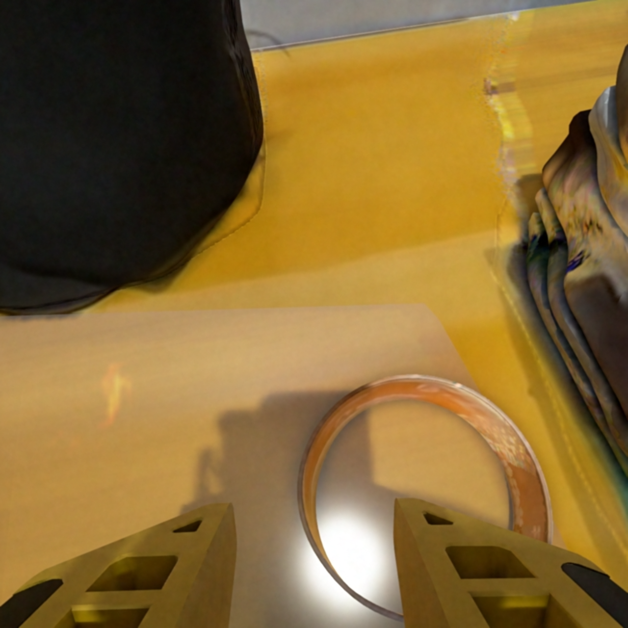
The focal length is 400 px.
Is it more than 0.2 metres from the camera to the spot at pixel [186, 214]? no
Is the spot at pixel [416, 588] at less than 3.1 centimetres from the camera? no
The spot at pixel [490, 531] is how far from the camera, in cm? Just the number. 7.1
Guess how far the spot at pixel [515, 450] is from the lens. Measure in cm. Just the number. 14.1
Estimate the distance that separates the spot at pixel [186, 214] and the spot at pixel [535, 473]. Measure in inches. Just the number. 6.4
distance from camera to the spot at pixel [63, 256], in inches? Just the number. 6.7
